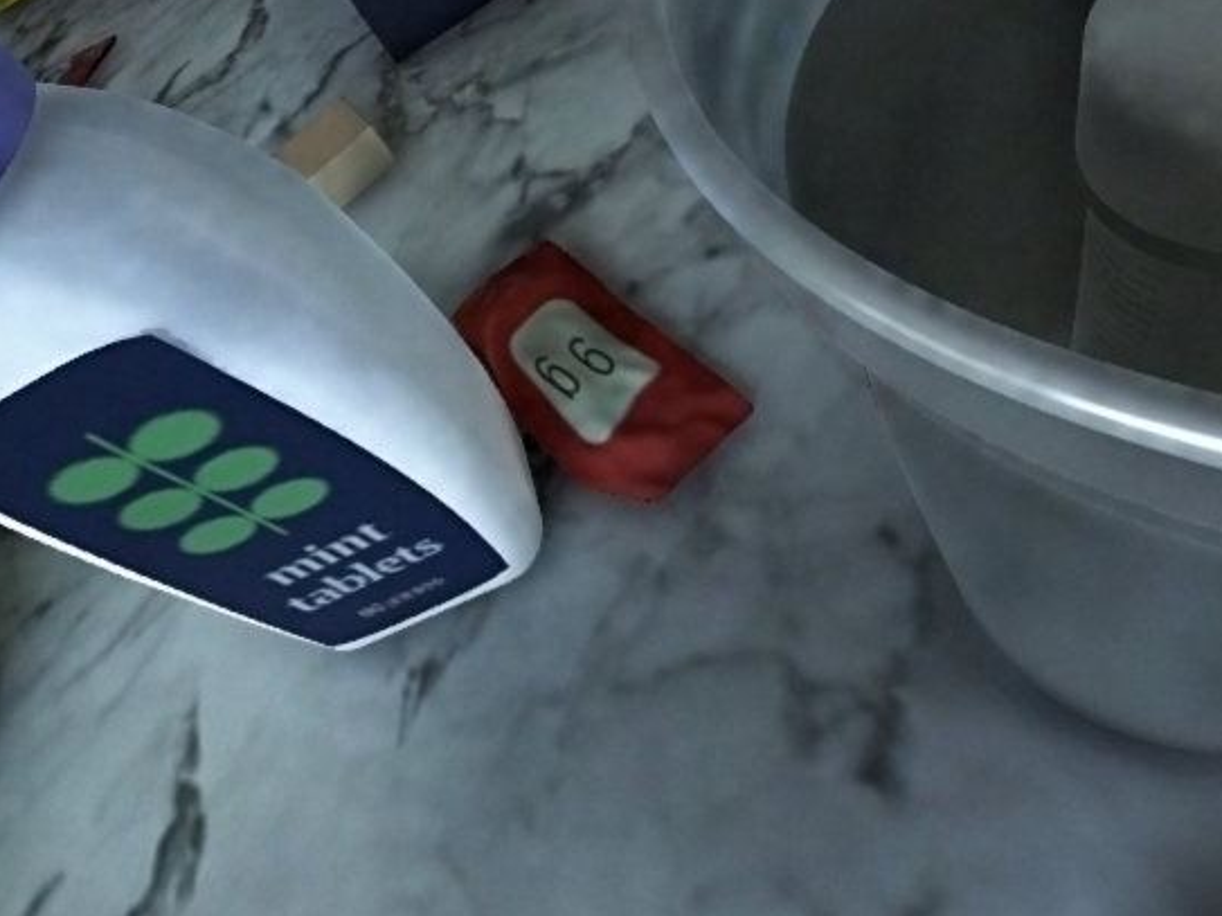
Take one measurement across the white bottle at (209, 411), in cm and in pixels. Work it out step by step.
Real size ≈ 6.5 cm
Opposite edges: (85, 560), (362, 230)
Size in pixels = √((362 - 85)² + (560 - 230)²) = 431 px
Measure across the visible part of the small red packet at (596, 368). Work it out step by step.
Real size ≈ 3.7 cm
Opposite edges: (531, 434), (645, 319)
Size in pixels = √((645 - 531)² + (434 - 319)²) = 162 px
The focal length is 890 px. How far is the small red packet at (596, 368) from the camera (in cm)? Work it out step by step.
Depth = focal length × real size / size in pixels = 890 × 3.7 / 162 = 20.3 cm
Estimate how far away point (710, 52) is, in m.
0.072
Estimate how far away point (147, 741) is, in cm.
20.5
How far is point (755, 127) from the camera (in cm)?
7.5
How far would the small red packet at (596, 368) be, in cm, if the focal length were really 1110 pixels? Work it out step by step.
Depth = focal length × real size / size in pixels = 1110 × 3.7 / 162 = 25.4 cm
